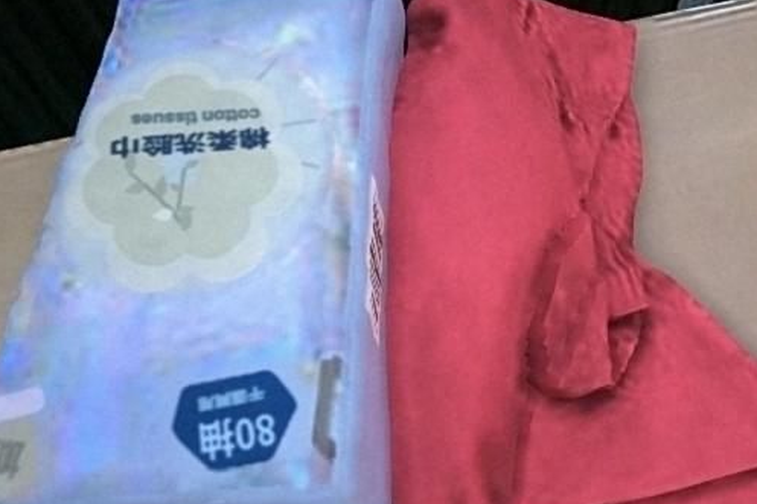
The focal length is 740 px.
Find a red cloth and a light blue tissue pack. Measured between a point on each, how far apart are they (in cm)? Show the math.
Red cloth: at (523, 233), depth ≈ 26.7 cm
Light blue tissue pack: at (200, 143), depth ≈ 25.4 cm
Offset across the image ≈ 11.6 cm
Depth offset = 26.7 - 25.4 = 1.3 cm
Straight-line distance = √(offset across the image² + depth offset²) = √(11.6² + 1.3²) = 11.7 cm
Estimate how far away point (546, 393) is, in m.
0.267
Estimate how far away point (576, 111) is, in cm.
32.2
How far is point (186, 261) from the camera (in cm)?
22.8
